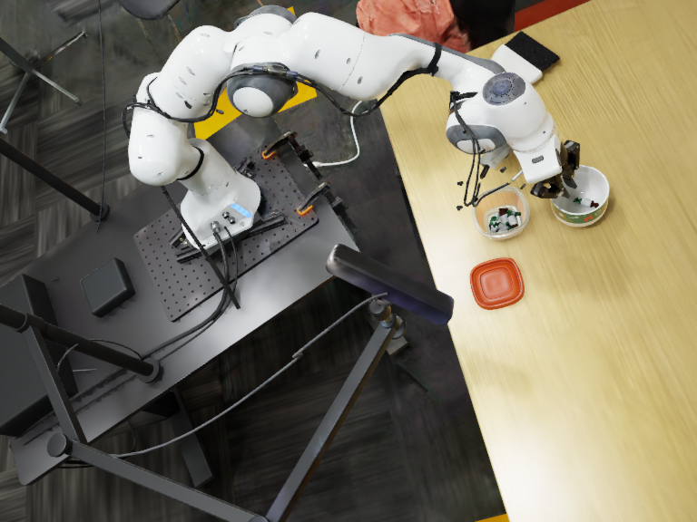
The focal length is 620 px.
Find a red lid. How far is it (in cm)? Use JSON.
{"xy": [502, 276], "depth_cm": 137.8}
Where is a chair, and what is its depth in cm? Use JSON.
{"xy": [161, 7], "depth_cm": 254.3}
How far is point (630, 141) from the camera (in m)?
1.41
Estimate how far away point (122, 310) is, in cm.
163.0
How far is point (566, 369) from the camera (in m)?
1.26
